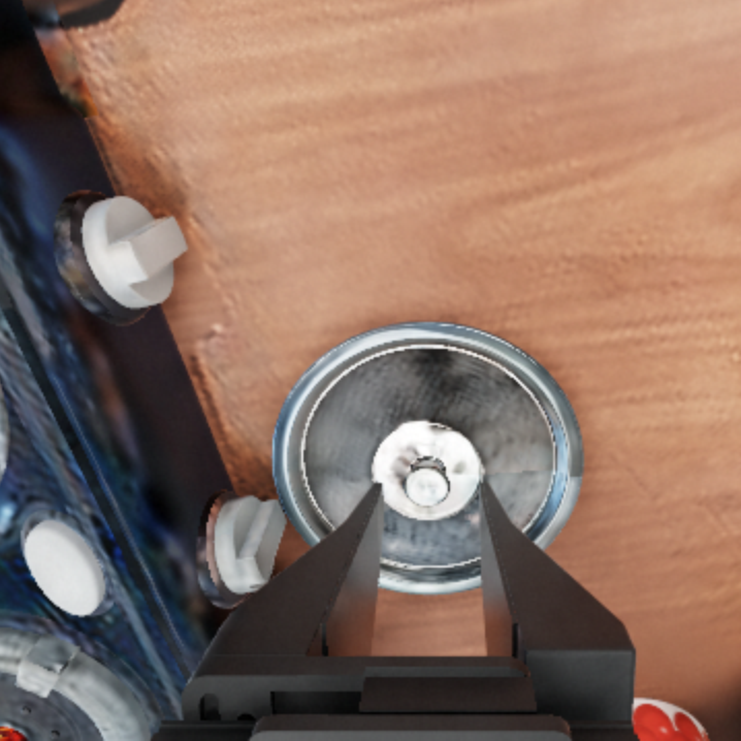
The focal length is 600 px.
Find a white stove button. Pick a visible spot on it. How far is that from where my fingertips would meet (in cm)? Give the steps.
Where the fingertips would meet: pixel (431, 500), depth ≈ 18.8 cm
White stove button: pixel (67, 560), depth ≈ 15.6 cm
Forward = object depth − fingertip depth = 15.6 − 18.8 = -3.2 cm
Right of the fingertips ≈ -9.3 cm
Down from the fingertips ≈ 0.8 cm
Distance = √(forward² + right² + down²) = √((-3.2)² + (-9.3)² + 0.8²) = 9.9 cm
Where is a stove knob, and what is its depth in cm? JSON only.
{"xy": [145, 248], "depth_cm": 14.8}
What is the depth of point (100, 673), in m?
0.17
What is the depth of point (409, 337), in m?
0.18
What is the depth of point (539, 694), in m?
0.11
